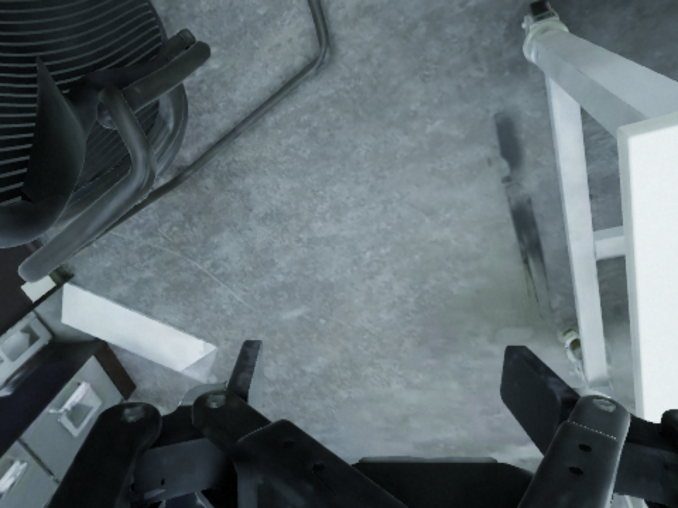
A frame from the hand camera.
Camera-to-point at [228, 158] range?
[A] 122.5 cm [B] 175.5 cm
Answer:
A
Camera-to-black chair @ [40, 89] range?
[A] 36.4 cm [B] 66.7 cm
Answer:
A
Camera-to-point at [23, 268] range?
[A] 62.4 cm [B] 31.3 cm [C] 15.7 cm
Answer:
A
